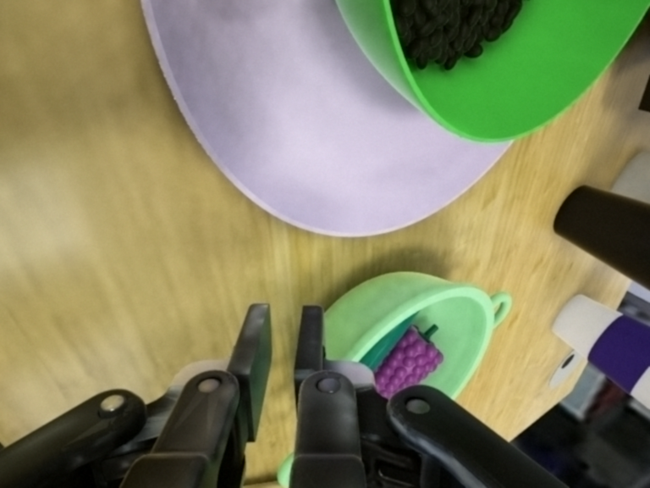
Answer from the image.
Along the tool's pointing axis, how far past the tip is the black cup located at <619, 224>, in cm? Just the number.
21.8
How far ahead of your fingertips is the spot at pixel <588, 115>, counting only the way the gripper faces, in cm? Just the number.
23.8
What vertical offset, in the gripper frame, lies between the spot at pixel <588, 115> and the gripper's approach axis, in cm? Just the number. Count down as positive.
-5.5
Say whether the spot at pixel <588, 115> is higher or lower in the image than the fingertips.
higher
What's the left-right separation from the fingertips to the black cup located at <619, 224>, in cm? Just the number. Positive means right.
26.5
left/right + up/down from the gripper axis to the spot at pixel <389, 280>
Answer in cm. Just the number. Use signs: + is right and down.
5.2, 3.7
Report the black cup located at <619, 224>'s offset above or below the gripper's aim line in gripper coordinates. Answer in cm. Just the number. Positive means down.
3.3
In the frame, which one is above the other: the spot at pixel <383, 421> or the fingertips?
the fingertips
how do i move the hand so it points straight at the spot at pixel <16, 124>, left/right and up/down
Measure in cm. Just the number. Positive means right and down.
-9.0, -6.3
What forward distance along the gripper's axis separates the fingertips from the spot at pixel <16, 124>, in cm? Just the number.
2.5
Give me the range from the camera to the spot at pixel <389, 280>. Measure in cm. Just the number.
25.4
